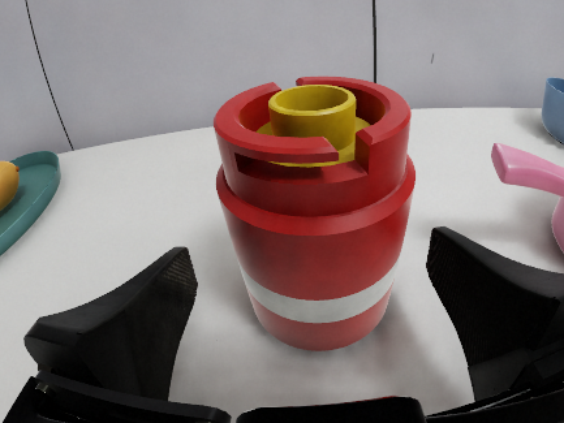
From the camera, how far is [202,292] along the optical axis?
0.536 ft

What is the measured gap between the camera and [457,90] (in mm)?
316

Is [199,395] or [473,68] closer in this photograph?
[199,395]

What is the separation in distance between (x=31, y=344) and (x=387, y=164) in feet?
0.339

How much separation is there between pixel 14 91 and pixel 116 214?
293 millimetres

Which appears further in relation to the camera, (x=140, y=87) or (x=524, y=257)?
(x=140, y=87)

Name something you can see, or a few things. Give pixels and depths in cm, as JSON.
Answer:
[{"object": "can", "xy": [285, 244], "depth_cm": 8.4}]

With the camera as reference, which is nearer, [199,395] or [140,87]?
[199,395]

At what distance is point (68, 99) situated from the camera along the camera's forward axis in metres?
0.308

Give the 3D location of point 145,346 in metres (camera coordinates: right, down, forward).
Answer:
(-0.041, 0.042, 0.082)

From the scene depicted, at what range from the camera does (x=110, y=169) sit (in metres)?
0.287

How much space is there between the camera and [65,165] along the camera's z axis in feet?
1.025

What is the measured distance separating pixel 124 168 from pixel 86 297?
160 mm

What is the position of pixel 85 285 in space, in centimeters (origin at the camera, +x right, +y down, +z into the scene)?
(-12.8, 5.1, 17.0)

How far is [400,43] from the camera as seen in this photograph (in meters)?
0.283

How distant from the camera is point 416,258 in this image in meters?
0.164

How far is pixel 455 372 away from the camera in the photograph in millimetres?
110

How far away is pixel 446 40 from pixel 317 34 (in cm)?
15.2
